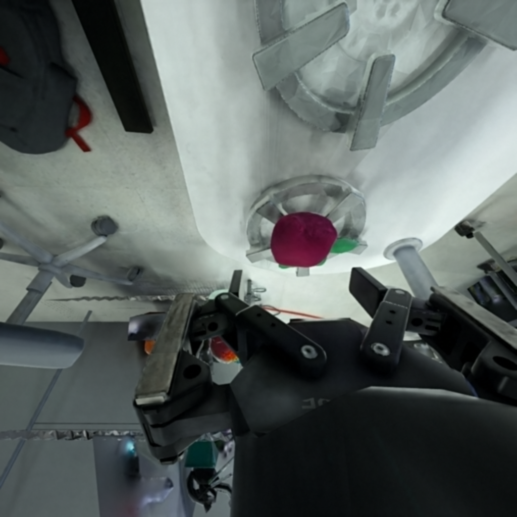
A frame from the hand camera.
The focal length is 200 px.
1. Would the hand remain short of the surface at column 370, row 189 following a 0.1 meters forward move along its axis? Return JSON.
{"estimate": false}
2. If the end effector should aim straight at the surface at column 314, row 161, what in-plane move is needed? Answer in m. Return JSON. Use signs: + is right and down.
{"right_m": 0.019, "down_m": -0.088}
3. tool tip to the surface at column 225, row 167, distance please
Answer in m. Return JSON.
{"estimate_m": 0.110}
4. Operator question: is the surface at column 370, row 189 to the gripper's left in this view? Return JSON.
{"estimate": false}
5. Where is the surface at column 370, row 189 vertically relative to where my hand is pointing, in the wrist camera image? Answer in m. Return JSON. Positive means down.
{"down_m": -0.065}
